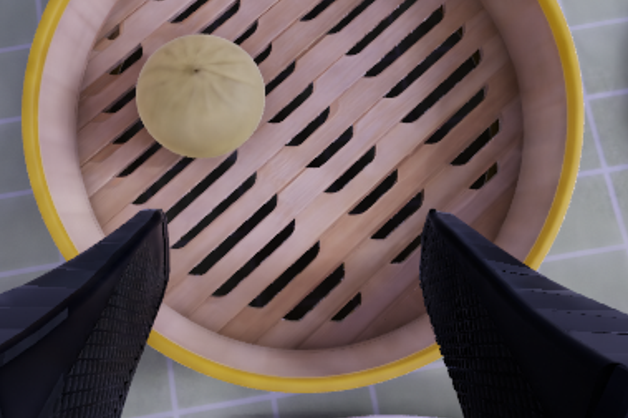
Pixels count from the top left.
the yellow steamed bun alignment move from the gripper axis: 4 cm to the left, 2 cm up
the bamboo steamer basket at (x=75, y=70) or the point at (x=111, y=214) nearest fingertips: the point at (x=111, y=214)
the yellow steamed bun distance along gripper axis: 6 cm
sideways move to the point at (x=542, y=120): 11 cm to the right
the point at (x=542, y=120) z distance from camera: 19 cm
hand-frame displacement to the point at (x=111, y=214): 8 cm to the left, 4 cm down, 7 cm forward
